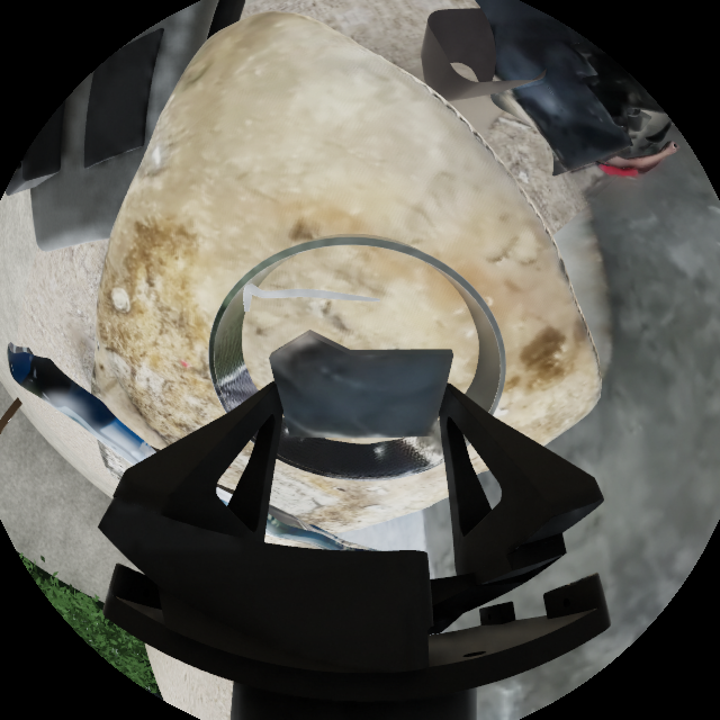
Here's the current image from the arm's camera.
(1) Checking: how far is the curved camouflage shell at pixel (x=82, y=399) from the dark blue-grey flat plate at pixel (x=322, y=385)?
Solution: 8.6 inches.
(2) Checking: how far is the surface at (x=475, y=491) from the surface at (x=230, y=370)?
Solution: 5.8 inches.
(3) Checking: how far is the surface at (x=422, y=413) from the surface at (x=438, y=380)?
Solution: 0.8 inches.
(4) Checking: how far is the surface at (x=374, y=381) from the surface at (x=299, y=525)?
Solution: 11.5 inches.
